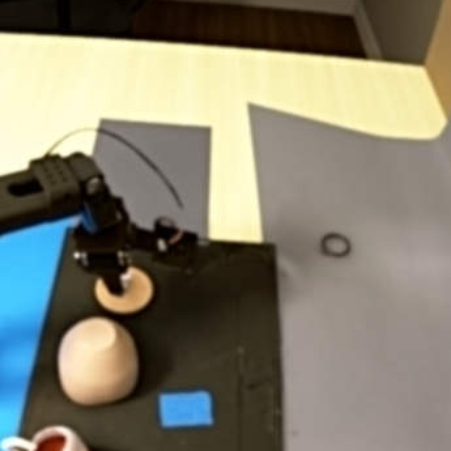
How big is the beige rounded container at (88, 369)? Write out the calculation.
Physical span ~ 7.6 cm
Opposite edges: (59, 360), (137, 360)
Apparent span = 137 - 59 = 78 px
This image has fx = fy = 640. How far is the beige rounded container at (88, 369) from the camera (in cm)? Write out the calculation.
Depth = focal length * physical span / apparent span = 640 * 7.6 / 78 = 62.4 cm
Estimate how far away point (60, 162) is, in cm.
53.3
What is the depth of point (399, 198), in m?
0.821
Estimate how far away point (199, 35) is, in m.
2.542
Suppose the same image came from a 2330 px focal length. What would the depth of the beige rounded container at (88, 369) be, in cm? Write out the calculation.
Depth = focal length * physical span / apparent span = 2330 * 7.6 / 78 = 227.0 cm
